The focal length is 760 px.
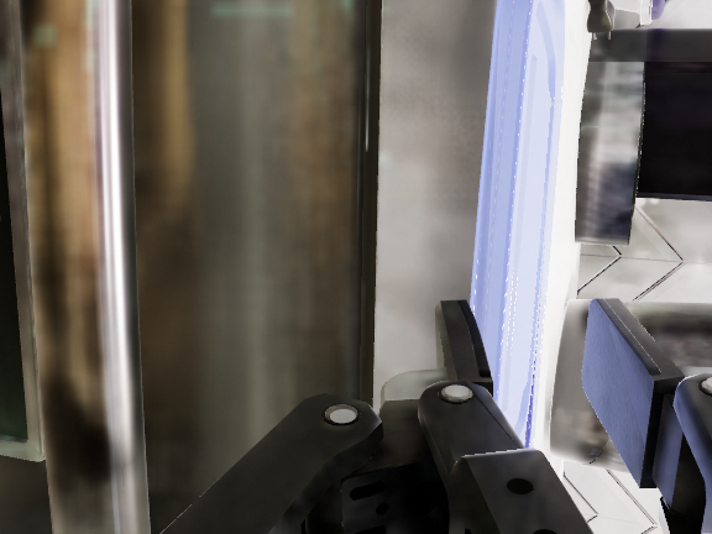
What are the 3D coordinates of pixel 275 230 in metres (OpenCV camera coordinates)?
(-0.025, -0.011, 0.239)

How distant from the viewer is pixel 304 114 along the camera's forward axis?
0.749ft

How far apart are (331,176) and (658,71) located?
0.47 metres

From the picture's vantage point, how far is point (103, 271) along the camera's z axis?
199mm

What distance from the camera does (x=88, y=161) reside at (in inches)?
7.62

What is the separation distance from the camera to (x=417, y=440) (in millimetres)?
115

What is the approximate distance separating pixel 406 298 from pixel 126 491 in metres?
0.10

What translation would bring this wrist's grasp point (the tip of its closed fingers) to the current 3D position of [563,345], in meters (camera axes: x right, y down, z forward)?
(0.111, 0.040, 0.376)

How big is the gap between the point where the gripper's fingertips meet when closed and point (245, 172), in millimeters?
112

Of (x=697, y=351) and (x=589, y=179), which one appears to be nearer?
(x=697, y=351)

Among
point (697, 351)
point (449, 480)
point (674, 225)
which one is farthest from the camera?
point (674, 225)

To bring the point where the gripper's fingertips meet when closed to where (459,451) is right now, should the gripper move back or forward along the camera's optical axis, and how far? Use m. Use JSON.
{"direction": "back", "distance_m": 0.062}

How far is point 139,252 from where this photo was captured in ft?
0.84

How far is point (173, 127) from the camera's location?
9.59 inches

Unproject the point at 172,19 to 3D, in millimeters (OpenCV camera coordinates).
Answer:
(-57, -77, 237)

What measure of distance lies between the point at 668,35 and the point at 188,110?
1.694ft

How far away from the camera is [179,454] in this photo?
26.7 cm

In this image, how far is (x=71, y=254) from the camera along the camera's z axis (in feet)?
0.66

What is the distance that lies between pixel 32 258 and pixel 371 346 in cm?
10.3

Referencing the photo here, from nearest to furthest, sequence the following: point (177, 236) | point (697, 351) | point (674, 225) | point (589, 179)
point (177, 236)
point (697, 351)
point (589, 179)
point (674, 225)

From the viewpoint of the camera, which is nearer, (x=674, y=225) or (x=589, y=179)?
(x=589, y=179)

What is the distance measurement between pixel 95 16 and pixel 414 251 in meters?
0.10

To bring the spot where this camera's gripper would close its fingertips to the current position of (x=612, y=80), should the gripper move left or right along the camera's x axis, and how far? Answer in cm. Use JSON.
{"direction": "right", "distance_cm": 16.3}

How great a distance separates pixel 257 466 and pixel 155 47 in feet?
0.58

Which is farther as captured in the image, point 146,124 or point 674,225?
point 674,225

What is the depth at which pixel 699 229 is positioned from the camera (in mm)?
768

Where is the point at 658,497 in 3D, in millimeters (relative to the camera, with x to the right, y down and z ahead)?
(332, 253, 832)
